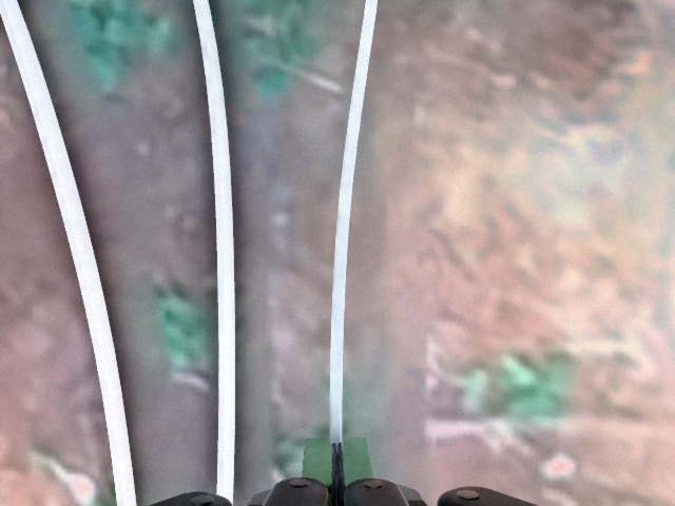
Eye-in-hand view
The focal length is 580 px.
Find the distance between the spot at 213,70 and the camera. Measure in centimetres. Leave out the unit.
22.7
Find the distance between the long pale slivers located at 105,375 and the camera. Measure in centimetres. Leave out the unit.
22.2
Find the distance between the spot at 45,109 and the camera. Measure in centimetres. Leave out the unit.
23.0
